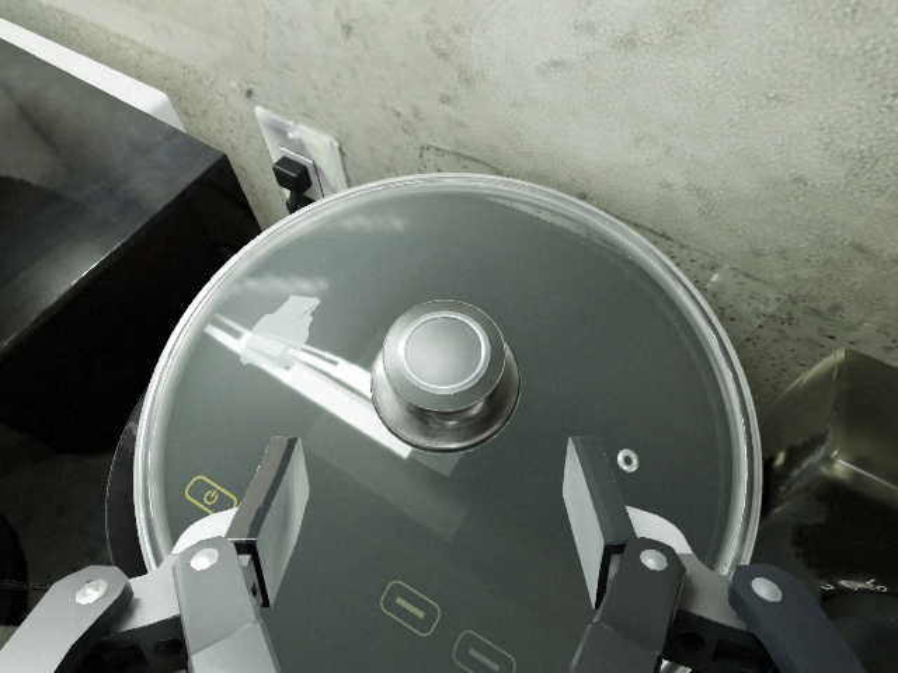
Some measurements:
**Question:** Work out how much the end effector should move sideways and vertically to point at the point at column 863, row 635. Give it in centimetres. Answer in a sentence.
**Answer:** To point right at the point at column 863, row 635, I need to shift 16.9cm to the right and 10.2cm down.

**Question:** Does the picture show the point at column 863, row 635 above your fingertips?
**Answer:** No.

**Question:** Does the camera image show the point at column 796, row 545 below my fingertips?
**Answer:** Yes.

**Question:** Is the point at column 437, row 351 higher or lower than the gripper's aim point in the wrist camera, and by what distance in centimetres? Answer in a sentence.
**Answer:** Aligning the fingers with the point at column 437, row 351, as seen in the wrist camera, takes a vertical move of 0.9cm up.

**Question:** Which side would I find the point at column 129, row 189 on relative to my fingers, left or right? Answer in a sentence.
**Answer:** With the gripper as reference, the point at column 129, row 189 sits to the left.

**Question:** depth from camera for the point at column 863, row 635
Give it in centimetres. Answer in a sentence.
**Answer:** In camera coordinates, the point at column 863, row 635 has a depth of 20.6cm.

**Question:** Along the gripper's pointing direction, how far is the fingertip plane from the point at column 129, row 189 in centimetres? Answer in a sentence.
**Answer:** In the gripper's forward direction, the gap from the tips to the point at column 129, row 189 measures 21.0cm.

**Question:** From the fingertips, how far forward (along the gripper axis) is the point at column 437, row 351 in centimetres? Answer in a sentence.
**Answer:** The fingertips would draw level with the point at column 437, row 351 after a forward move of 4.2cm.

